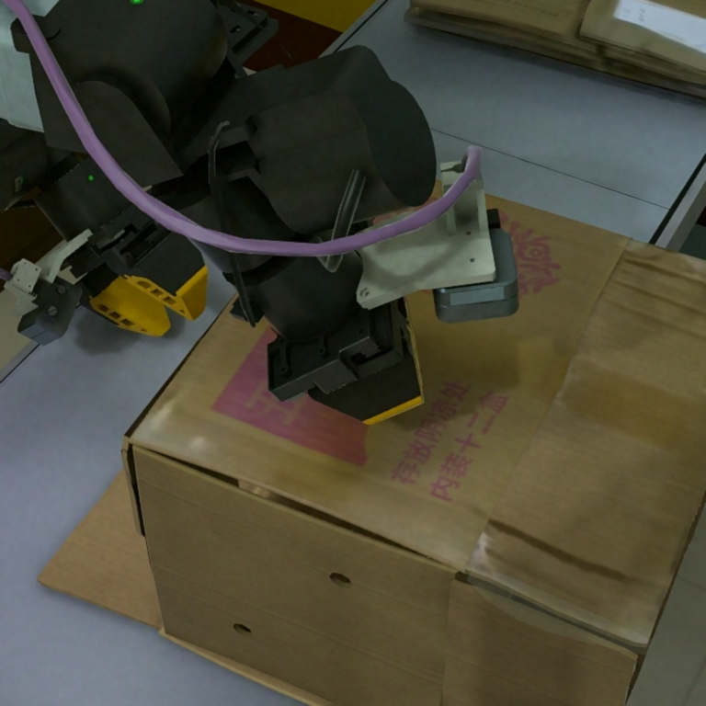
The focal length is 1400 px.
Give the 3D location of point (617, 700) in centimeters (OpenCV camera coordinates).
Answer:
(13.9, 18.2, 73.3)

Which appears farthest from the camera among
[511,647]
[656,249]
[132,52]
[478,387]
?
[656,249]

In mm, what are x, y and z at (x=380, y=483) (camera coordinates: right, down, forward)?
(15, 71, 759)

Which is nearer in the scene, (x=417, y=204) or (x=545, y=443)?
(x=417, y=204)

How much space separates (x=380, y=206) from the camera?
605mm

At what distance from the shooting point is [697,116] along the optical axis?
1.343 m

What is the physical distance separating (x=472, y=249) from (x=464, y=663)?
0.244m

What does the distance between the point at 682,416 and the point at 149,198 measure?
1.262ft

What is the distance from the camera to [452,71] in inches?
54.72

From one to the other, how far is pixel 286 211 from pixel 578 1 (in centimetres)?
84.9

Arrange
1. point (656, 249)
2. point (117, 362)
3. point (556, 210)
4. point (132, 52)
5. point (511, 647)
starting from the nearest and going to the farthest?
1. point (132, 52)
2. point (511, 647)
3. point (656, 249)
4. point (117, 362)
5. point (556, 210)

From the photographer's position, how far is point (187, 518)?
801mm

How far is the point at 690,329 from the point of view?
33.57 inches

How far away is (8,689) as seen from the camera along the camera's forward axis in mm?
894

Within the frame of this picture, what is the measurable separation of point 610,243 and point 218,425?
290 millimetres

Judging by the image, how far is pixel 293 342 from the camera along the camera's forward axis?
0.703 metres

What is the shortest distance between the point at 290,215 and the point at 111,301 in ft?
1.583

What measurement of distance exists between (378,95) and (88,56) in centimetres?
12.3

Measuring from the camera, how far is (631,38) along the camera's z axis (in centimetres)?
132.6

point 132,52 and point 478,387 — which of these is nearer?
point 132,52

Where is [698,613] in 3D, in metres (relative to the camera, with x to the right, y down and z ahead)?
(0.466, 0.351, 1.883)

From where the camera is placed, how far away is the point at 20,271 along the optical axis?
978mm

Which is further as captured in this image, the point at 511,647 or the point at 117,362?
the point at 117,362
